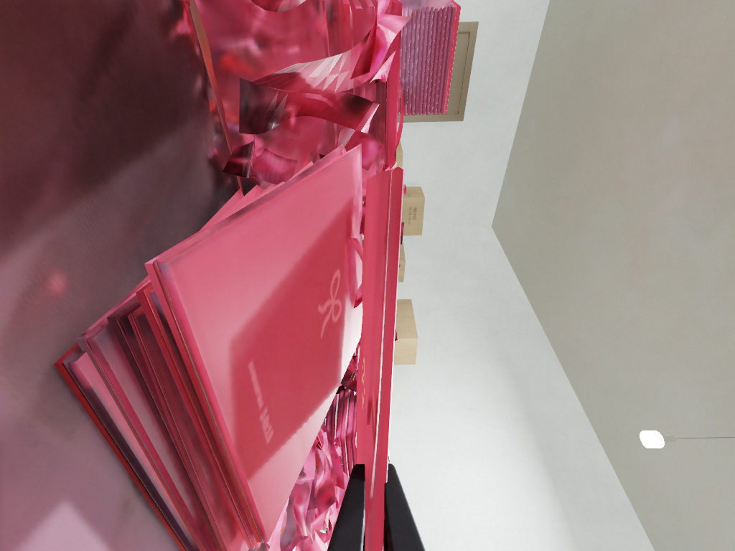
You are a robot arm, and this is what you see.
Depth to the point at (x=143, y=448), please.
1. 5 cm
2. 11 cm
2
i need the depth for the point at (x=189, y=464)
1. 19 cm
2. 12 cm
2
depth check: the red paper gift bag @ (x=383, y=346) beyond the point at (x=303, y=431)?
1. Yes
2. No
2
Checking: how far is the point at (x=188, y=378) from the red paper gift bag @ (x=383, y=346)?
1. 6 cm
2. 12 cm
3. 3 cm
1
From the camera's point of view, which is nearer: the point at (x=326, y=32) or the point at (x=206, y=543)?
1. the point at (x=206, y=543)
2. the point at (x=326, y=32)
1
